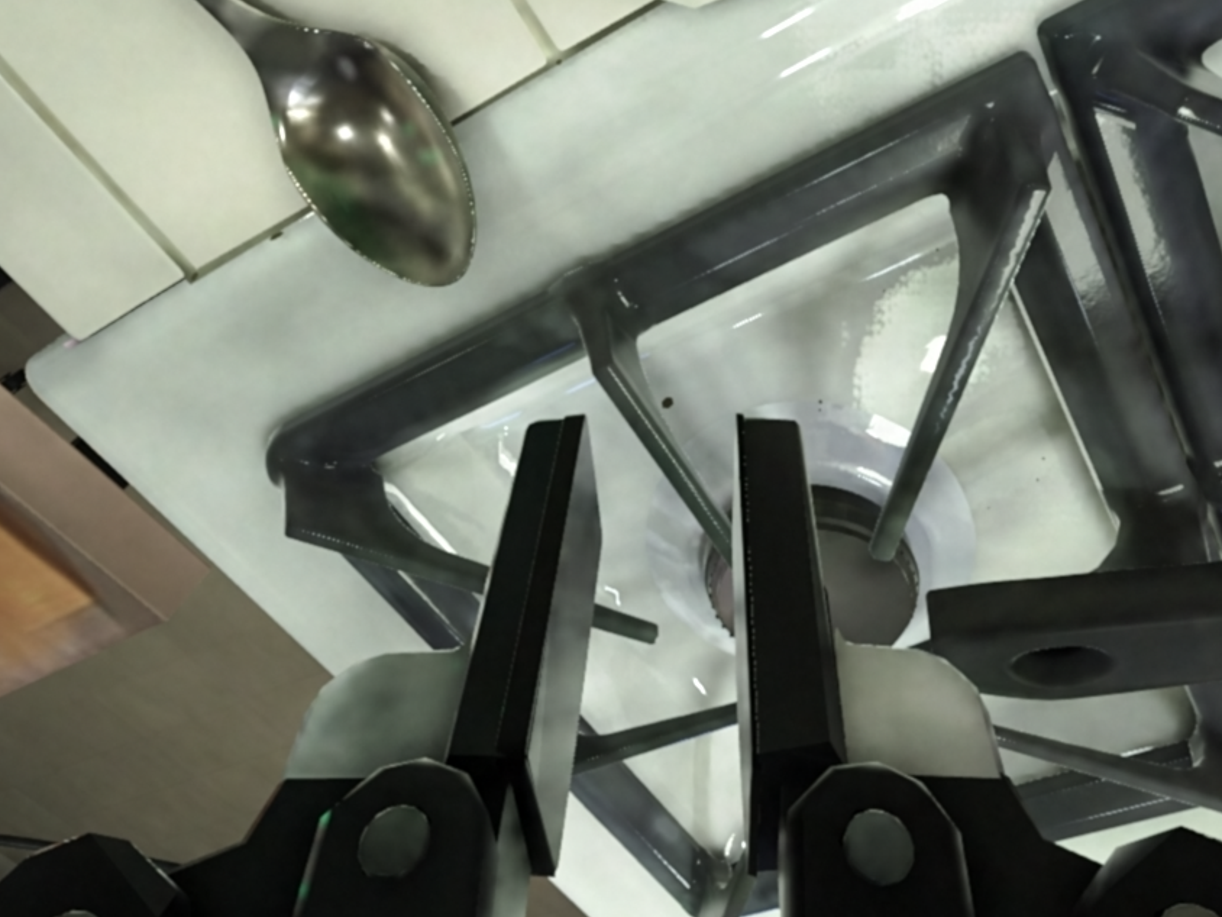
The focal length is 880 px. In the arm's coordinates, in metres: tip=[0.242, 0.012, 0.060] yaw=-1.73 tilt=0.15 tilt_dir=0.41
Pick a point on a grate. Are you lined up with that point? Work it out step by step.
Grate: pixel (1179, 299)
Going straight down, the gripper lands at: (727, 144)
Error right in the picture: about 0.107 m
Error up in the picture: about -0.033 m
Picture right, in the arm's axes = (cos(yaw), sin(yaw)) = (cos(-1.73), sin(-1.73)) = (-0.159, -0.987)
Picture up, in the arm's axes = (-sin(yaw), cos(yaw)) = (0.987, -0.159)
Move = error right * picture right + error up * picture up = 0.107 * (-0.159, -0.987) + (-0.033) * (0.987, -0.159) = (-0.050, -0.100) m
Target = tip + move = (0.242, 0.012) + (-0.050, -0.100) = (0.192, -0.088) m
Distance to move = sqrt((-0.050)^2 + (-0.100)^2) = 0.112 m
Lined up (within 0.02 m)? 0.112 >= 0.02, so no
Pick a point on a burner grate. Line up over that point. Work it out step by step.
Burner grate: pixel (972, 160)
Going straight down, the gripper lands at: (727, 144)
Error right in the picture: about 0.054 m
Error up in the picture: about 0.000 m
Picture right, in the arm's axes = (cos(yaw), sin(yaw)) = (cos(-1.73), sin(-1.73)) = (-0.159, -0.987)
Picture up, in the arm's axes = (-sin(yaw), cos(yaw)) = (0.987, -0.159)
Move = error right * picture right + error up * picture up = 0.054 * (-0.159, -0.987) + 0.000 * (0.987, -0.159) = (-0.009, -0.053) m
Target = tip + move = (0.242, 0.012) + (-0.009, -0.053) = (0.233, -0.041) m
Distance to move = sqrt((-0.009)^2 + (-0.053)^2) = 0.054 m
Already lined up (within 0.02 m)? 0.054 >= 0.02, so no
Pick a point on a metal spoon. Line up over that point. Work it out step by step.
Metal spoon: pixel (329, 132)
Going straight down, the gripper lands at: (727, 144)
Error right in the picture: about -0.088 m
Error up in the picture: about 0.004 m
Picture right, in the arm's axes = (cos(yaw), sin(yaw)) = (cos(-1.73), sin(-1.73)) = (-0.159, -0.987)
Picture up, in the arm's axes = (-sin(yaw), cos(yaw)) = (0.987, -0.159)
Move = error right * picture right + error up * picture up = -0.088 * (-0.159, -0.987) + 0.004 * (0.987, -0.159) = (0.018, 0.086) m
Target = tip + move = (0.242, 0.012) + (0.018, 0.086) = (0.260, 0.098) m
Distance to move = sqrt(0.018^2 + 0.086^2) = 0.088 m
Already lined up (within 0.02 m)? 0.088 >= 0.02, so no
